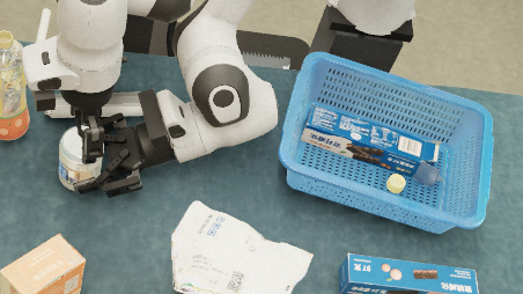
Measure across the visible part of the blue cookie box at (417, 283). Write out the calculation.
True span ≈ 22.3 cm
Opposite edges: (339, 273), (479, 291)
Span in pixels = √((479 - 339)² + (291 - 273)²) = 141 px
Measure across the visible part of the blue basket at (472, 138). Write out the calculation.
True span ≈ 35.7 cm
Opposite edges: (286, 113), (490, 177)
Span in pixels = √((490 - 286)² + (177 - 113)²) = 214 px
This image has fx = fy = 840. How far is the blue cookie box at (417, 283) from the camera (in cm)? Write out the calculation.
Depth = focal length · true span / span in pixels = 840 · 22.3 / 141 = 132.9 cm
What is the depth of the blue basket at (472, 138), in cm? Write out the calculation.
Depth = focal length · true span / span in pixels = 840 · 35.7 / 214 = 140.1 cm
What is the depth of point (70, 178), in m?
1.324
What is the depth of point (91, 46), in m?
1.069
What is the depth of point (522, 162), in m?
1.586
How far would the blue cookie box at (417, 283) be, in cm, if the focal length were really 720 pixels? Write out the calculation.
Depth = focal length · true span / span in pixels = 720 · 22.3 / 141 = 113.9 cm
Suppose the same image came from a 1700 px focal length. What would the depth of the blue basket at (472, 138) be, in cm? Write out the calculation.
Depth = focal length · true span / span in pixels = 1700 · 35.7 / 214 = 283.6 cm
